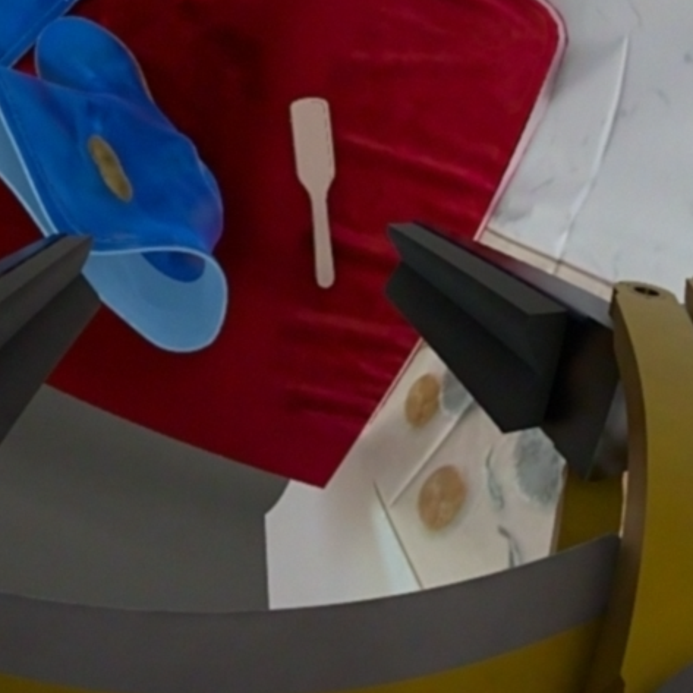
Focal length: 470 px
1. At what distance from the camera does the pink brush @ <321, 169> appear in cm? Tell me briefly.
38.7 centimeters from the camera.
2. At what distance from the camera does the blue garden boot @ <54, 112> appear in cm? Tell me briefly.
17.1 centimeters from the camera.
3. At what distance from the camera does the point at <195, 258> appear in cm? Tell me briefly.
30.3 centimeters from the camera.
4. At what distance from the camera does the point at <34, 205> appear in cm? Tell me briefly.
14.2 centimeters from the camera.
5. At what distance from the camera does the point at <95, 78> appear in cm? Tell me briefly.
27.9 centimeters from the camera.
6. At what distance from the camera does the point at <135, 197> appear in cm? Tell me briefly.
22.3 centimeters from the camera.
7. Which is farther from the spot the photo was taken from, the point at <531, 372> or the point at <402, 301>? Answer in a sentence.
I'd go with the point at <402, 301>.
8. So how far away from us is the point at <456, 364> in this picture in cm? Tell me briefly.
Looks like 8.7 centimeters.
